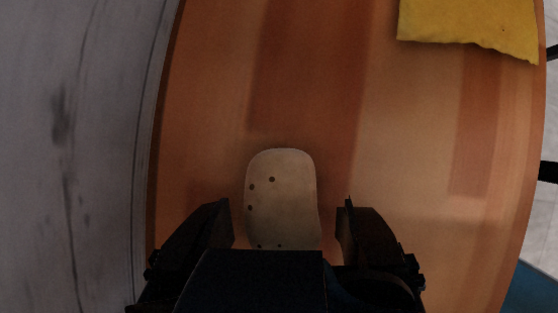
Along the gripper's pointing direction, how far is the fingertip plane from the point at [379, 141] in inches?
It's 1.6 inches.
The gripper needs to line up with the point at [379, 141]; what side-to-side move does that take in inches?
That's 2.0 inches right.
Up or down relative to the camera picture to get the arm pointing at the point at [379, 141]?
Go up to aim at the point at [379, 141].
What planar move lines the claw up with the point at [452, 283], no forward motion in inches?
Adjust 4.2 inches right and 2.4 inches down.
